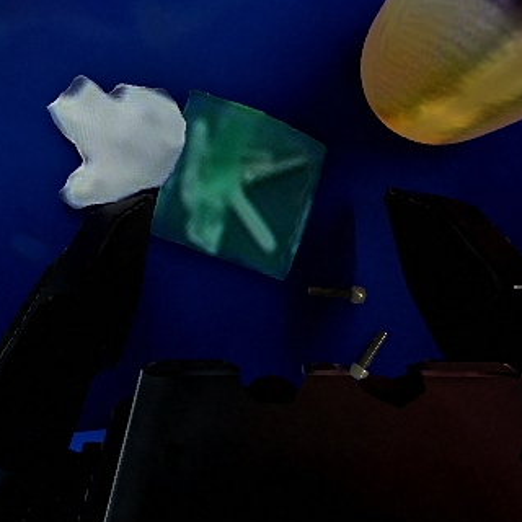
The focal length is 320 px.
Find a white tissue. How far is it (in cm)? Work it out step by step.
Pixel: (129, 155)
Edge pixels: (73, 142), (185, 127)
Size in pixels = sqrt((185 - 73)^2 + (142 - 127)^2) = 113 px
Actual size: about 4.2 cm
Distance from the camera = focal length * actual size / size in pixels = 320 * 4.2 / 113 = 11.9 cm
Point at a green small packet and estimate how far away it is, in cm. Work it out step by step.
Pixel: (227, 204)
Edge pixels: (214, 256), (264, 112)
Size in pixels = sqrt((264 - 214)^2 + (256 - 112)^2) = 152 px
Actual size: about 5.7 cm
Distance from the camera = focal length * actual size / size in pixels = 320 * 5.7 / 152 = 12.0 cm
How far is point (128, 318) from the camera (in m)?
0.084
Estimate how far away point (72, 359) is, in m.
0.068
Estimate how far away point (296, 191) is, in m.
0.119
